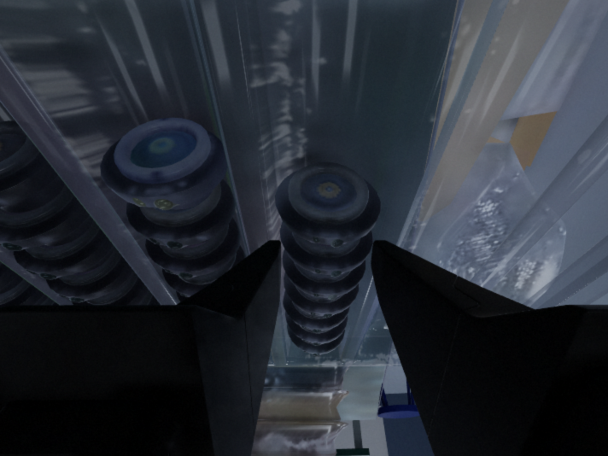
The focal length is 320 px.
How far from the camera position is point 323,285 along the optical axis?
14.4 centimetres

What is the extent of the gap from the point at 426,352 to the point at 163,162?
3.55 inches

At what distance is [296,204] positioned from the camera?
0.374 ft

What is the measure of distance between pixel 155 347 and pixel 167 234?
0.08 meters

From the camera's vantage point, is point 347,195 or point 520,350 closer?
point 520,350

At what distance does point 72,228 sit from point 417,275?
0.390ft

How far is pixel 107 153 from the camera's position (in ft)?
0.34

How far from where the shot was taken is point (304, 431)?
0.32 meters

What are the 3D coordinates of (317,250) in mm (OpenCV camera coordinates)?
(5, 9, 127)

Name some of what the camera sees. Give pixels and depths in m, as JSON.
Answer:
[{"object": "blue-grey round flanged component", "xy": [162, 178], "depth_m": 0.094}, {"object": "dark round flanged component", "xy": [302, 197], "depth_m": 0.119}]

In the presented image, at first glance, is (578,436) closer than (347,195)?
Yes

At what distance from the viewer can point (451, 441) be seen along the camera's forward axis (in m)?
0.07

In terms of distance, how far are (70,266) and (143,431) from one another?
112 millimetres

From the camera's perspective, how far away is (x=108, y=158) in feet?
0.34

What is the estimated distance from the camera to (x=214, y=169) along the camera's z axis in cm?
9.9

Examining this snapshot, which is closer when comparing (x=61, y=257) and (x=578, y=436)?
(x=578, y=436)

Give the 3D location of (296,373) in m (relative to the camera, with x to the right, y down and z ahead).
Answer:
(-0.008, 0.154, 0.341)

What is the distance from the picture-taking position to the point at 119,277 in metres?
0.15
